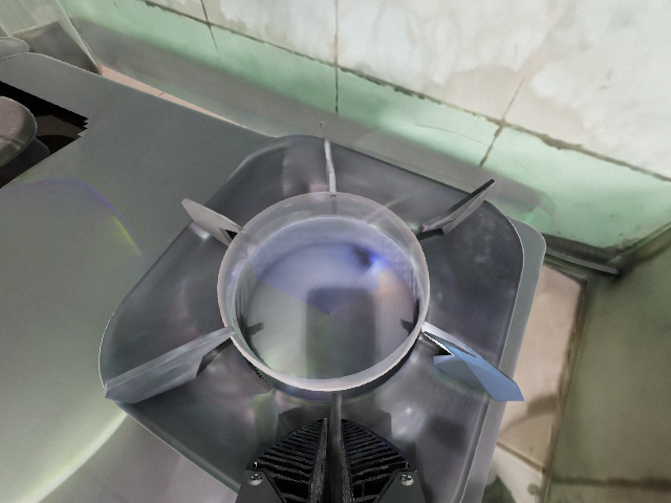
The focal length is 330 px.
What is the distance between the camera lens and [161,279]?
8.62 inches

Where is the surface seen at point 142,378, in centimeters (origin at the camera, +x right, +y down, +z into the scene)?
(-9.4, 6.2, 16.3)

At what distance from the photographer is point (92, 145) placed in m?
0.366

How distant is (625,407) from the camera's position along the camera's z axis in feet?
0.968

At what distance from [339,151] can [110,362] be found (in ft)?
0.681

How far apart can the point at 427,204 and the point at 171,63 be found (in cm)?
55.7

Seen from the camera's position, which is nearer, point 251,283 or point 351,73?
point 251,283

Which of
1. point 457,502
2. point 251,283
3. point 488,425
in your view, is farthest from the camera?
point 251,283

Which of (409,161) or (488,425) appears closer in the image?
(488,425)

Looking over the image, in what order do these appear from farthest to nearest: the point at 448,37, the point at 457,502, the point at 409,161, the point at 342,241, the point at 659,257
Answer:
the point at 409,161 → the point at 659,257 → the point at 448,37 → the point at 342,241 → the point at 457,502

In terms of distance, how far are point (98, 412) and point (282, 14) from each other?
1.422 feet

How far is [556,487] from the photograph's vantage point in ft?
1.086

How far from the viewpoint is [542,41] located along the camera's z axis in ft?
0.937

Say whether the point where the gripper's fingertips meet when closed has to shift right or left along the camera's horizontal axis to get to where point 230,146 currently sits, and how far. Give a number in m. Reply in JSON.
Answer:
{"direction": "left", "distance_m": 0.118}

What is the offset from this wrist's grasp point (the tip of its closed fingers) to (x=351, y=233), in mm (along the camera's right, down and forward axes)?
(15, -104, 96)

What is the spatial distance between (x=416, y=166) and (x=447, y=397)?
13.76 inches

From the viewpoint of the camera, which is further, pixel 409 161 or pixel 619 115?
pixel 409 161

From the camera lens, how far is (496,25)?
29.4 cm

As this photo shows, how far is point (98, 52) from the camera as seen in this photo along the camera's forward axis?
66.4 cm

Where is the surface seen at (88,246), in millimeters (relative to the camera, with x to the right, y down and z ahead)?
(-217, -4, 293)

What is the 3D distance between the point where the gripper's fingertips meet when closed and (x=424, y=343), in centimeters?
7.6

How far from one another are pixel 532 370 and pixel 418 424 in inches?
11.44

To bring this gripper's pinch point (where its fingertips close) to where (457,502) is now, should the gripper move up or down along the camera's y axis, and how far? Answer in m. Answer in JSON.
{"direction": "down", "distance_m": 0.032}

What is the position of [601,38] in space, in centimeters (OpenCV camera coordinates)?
(21.1, -17.0, 26.5)

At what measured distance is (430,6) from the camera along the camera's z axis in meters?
0.308

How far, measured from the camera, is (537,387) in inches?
15.41

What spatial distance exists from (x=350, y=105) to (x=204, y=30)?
0.785ft
